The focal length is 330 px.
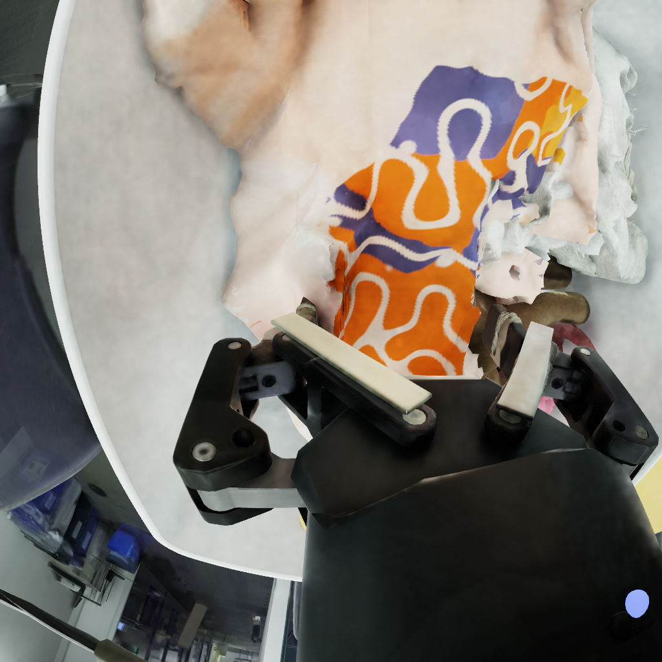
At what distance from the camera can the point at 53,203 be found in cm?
6.7

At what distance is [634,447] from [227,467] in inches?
4.40

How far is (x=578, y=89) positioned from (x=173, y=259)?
0.667ft

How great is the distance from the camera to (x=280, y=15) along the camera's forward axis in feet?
0.241

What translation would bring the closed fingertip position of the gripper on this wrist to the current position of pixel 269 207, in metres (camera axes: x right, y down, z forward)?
(-0.072, -0.056, 0.002)

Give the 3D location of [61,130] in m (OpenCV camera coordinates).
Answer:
(-0.077, -0.057, 0.059)

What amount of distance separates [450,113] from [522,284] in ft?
0.388

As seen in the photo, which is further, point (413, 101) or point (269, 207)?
point (269, 207)

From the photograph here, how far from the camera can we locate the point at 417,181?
10.2 centimetres

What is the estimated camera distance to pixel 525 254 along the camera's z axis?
0.521ft

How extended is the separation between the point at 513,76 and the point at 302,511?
5.55 inches

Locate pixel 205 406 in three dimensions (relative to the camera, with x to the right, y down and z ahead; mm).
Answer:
(-34, 20, 82)

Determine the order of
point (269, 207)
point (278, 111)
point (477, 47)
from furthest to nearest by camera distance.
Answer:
point (269, 207) > point (278, 111) > point (477, 47)

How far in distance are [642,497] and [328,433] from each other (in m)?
0.863

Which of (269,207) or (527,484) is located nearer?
(527,484)

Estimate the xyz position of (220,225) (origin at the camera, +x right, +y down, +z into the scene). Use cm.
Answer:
(-7.3, -6.9, 20.1)

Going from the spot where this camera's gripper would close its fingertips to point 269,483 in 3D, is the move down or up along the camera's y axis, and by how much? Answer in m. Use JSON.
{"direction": "down", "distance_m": 0.049}

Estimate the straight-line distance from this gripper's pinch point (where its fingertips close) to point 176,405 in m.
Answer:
0.146

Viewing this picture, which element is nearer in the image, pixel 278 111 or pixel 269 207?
pixel 278 111

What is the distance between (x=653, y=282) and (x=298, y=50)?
0.740 feet

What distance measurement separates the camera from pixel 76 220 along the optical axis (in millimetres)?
79

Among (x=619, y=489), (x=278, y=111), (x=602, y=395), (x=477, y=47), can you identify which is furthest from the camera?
(x=278, y=111)

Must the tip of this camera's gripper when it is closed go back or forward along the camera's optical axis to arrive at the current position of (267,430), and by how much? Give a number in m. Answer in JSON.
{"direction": "forward", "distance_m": 0.109}

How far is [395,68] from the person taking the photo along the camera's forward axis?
3.02 inches

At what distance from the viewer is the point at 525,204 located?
14.0 cm

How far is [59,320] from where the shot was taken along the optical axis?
84mm

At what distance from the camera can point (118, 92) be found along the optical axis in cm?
7.5
